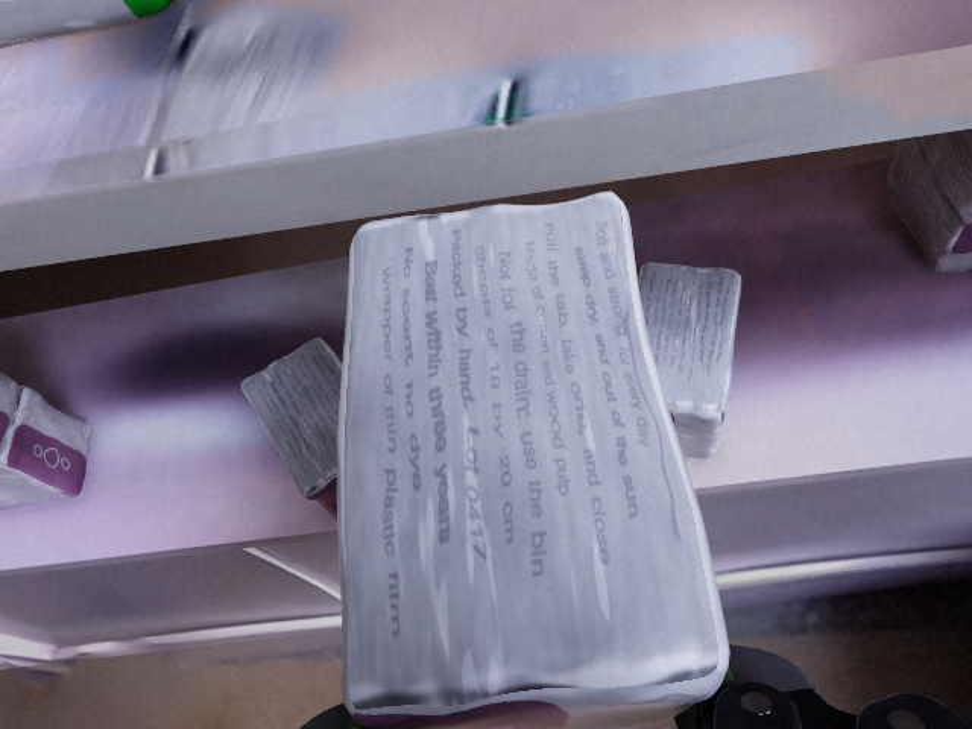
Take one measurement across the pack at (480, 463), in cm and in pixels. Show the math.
Real span ~ 6.0 cm
Endpoints: (337, 468), (684, 458)
Span in the image = sqrt((684 - 337)**2 + (468 - 458)**2) = 347 px
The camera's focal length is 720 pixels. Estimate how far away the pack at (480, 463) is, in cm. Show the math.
Distance = focal length * real span / span in the image = 720 * 6.0 / 347 = 12.4 cm
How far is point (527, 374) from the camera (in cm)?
13.2
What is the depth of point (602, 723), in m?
0.139
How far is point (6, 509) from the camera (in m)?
0.540
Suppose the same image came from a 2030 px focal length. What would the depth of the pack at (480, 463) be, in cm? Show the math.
Distance = focal length * real span / span in the image = 2030 * 6.0 / 347 = 35.1 cm
